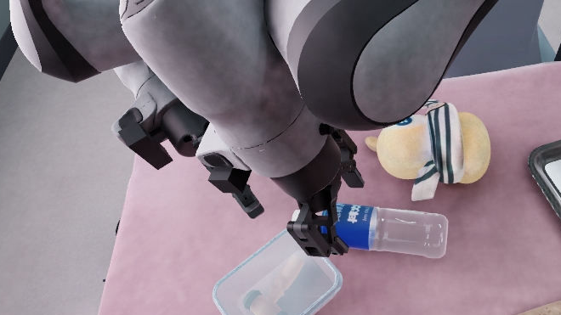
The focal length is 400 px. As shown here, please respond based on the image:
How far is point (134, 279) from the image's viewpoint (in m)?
0.63

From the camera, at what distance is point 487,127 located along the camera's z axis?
23.63 inches

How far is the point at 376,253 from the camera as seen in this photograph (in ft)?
1.77

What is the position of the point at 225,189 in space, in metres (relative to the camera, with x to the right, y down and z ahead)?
(-0.050, 0.034, 0.423)

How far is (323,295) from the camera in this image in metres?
0.47

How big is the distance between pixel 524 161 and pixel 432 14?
45.5 centimetres

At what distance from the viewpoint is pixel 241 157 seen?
1.183 ft

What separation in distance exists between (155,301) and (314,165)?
1.176ft

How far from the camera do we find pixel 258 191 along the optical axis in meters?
0.66

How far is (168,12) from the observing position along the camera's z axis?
25.8cm

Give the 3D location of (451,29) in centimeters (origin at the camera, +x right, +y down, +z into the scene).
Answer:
(9.9, -7.4, 21.7)

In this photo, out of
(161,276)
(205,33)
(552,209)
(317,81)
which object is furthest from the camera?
(161,276)

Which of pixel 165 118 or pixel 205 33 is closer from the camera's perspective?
pixel 205 33

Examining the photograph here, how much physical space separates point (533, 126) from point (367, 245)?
0.34 meters

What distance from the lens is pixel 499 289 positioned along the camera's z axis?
1.507ft

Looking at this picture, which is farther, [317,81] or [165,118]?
[165,118]

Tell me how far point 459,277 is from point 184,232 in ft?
1.35
